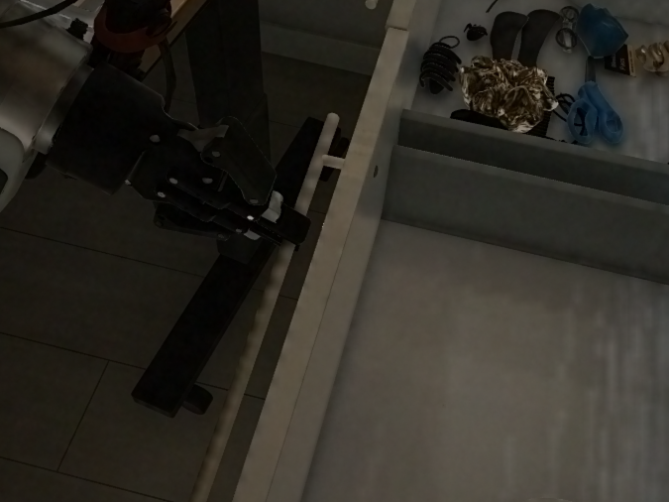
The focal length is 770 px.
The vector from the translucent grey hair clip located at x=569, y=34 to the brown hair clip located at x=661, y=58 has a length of 107 millimetres.
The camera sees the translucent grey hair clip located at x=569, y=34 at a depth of 876 millimetres.
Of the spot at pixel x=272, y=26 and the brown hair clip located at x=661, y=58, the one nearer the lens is the brown hair clip located at x=661, y=58.
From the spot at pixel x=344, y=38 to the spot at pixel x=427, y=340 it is 1107 millimetres.
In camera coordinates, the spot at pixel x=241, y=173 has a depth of 493 millimetres.
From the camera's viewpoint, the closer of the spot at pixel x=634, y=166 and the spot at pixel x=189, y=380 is the spot at pixel x=634, y=166.
